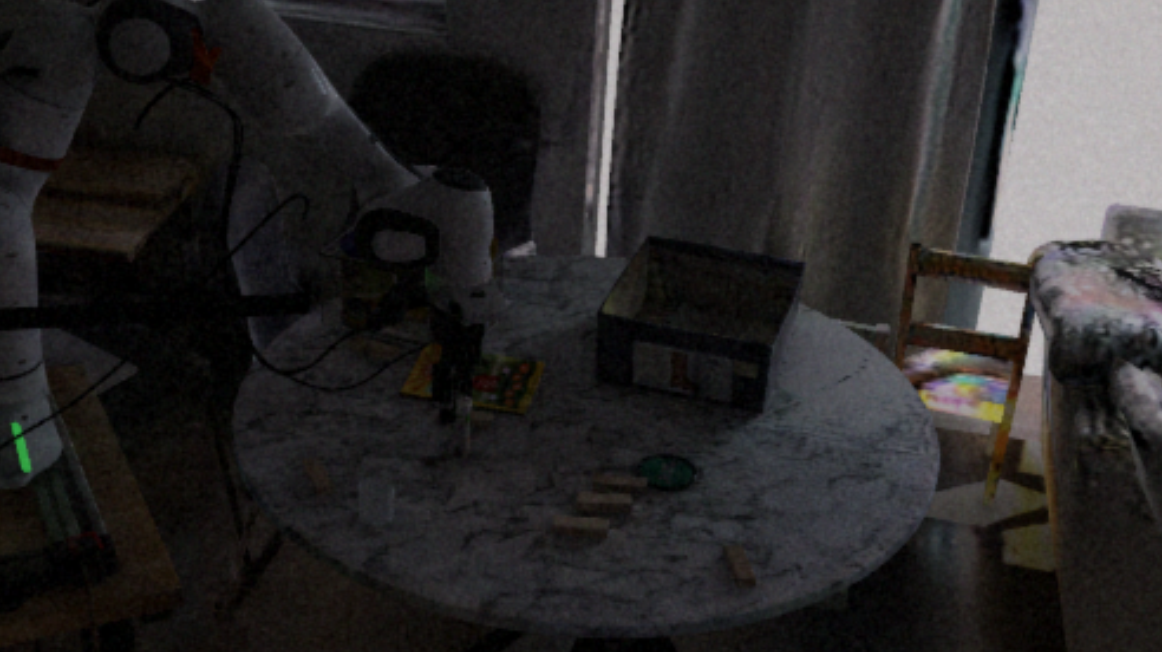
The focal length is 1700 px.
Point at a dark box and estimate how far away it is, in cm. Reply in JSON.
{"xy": [721, 343], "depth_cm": 253.6}
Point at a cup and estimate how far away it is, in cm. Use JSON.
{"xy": [374, 497], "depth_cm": 221.4}
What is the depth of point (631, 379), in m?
2.60
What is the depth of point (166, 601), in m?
2.13
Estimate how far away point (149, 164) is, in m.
3.89
